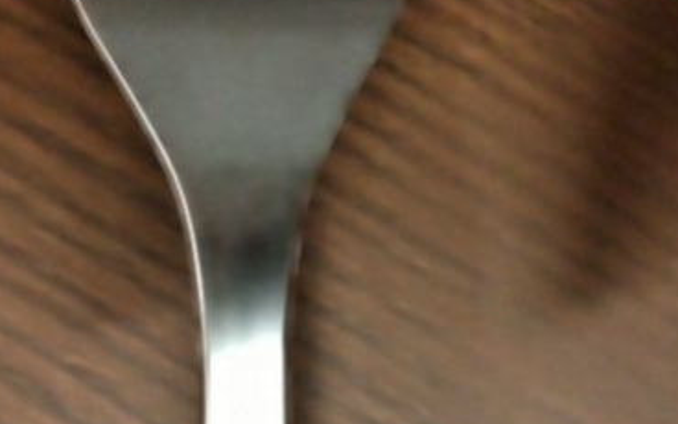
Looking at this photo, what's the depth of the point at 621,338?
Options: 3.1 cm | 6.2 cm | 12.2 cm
12.2 cm
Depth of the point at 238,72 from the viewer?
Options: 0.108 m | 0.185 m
0.108 m
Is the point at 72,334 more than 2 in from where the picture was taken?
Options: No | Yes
Yes
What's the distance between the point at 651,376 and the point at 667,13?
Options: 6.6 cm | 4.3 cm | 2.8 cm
2.8 cm
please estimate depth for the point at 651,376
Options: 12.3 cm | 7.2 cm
12.3 cm
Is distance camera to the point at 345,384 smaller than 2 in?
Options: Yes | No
No
